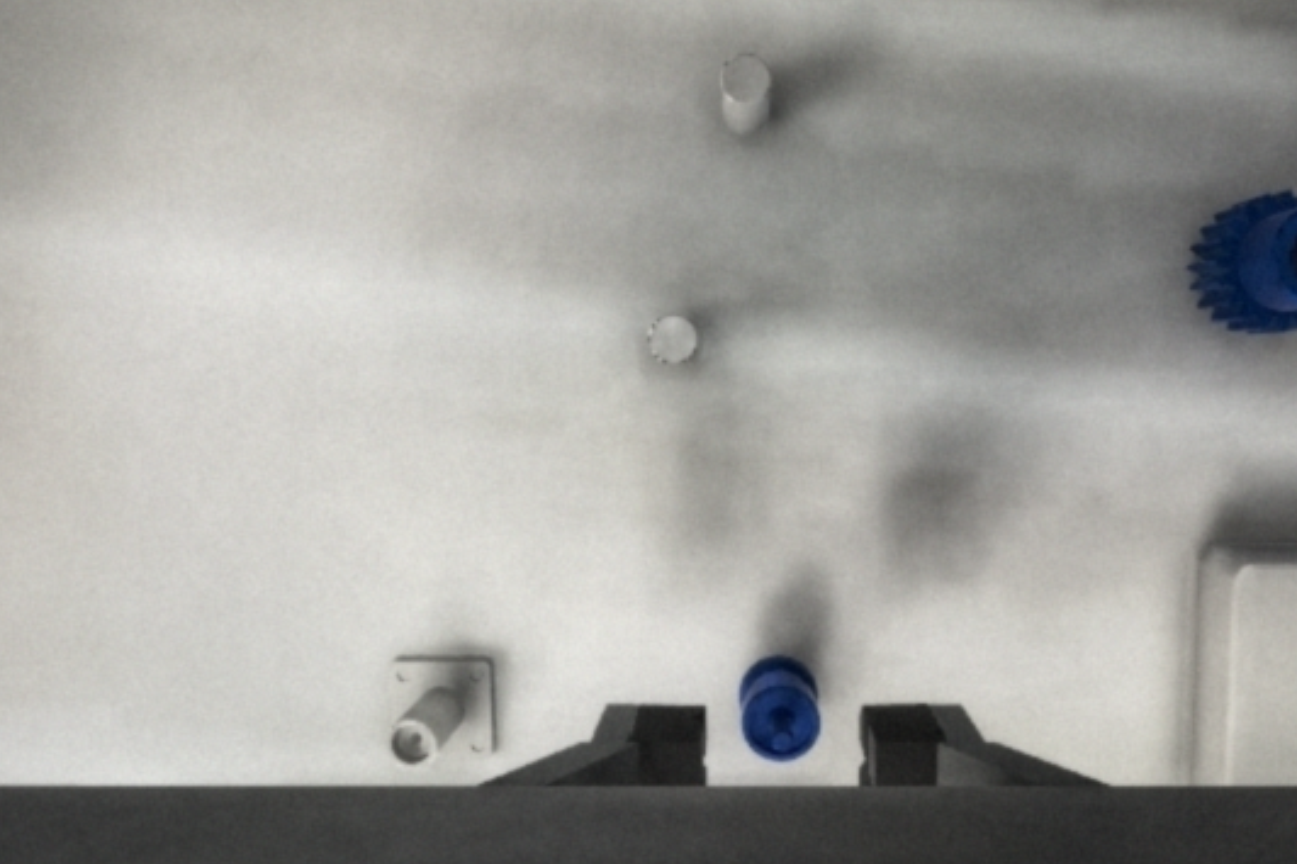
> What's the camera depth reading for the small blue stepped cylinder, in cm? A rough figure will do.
16 centimetres
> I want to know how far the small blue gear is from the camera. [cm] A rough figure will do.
15 centimetres
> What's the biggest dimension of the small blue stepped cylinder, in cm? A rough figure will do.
2 centimetres
